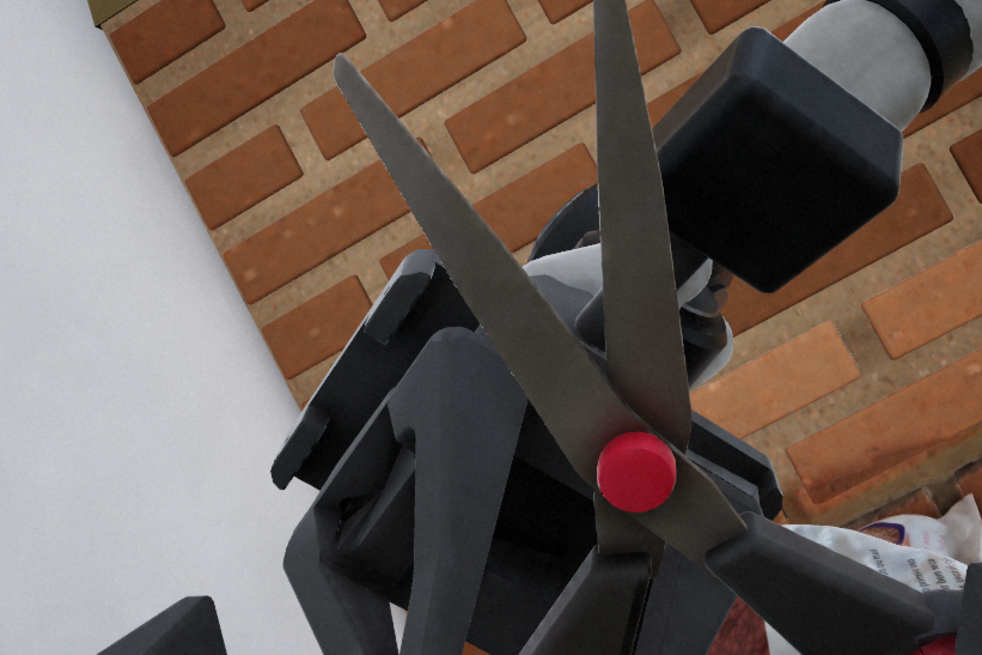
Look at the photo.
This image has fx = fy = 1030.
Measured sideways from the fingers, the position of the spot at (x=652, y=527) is 8 mm right.
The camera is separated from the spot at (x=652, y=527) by 134 mm.
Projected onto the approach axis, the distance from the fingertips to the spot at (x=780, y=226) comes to 107 mm.
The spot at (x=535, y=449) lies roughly 97 mm from the fingertips.
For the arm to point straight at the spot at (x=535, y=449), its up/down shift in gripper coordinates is 36 mm down.
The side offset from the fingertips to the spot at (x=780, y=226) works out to 41 mm right.
